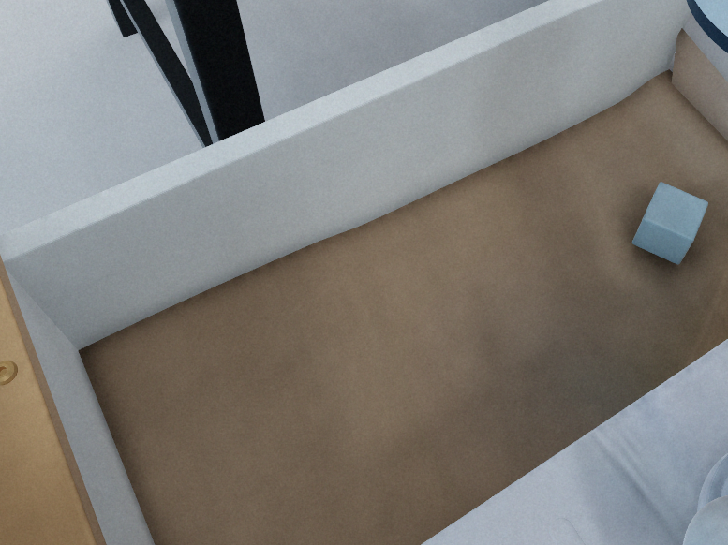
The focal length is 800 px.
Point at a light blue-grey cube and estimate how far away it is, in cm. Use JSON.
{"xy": [685, 211], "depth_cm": 36.7}
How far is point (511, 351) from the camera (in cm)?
35.1
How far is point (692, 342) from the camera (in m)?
0.36
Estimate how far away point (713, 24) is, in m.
0.15
